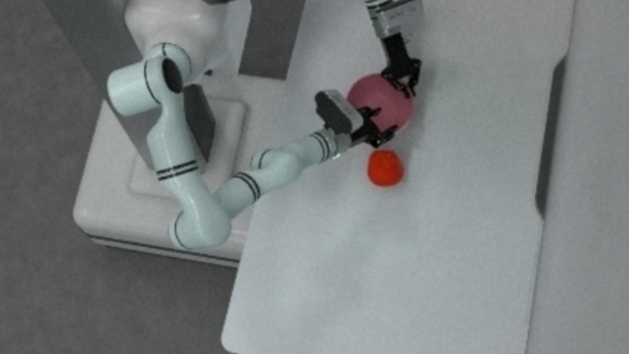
(1) Determine whether the red fruit is wider than 0.5 feet.
Solution: no
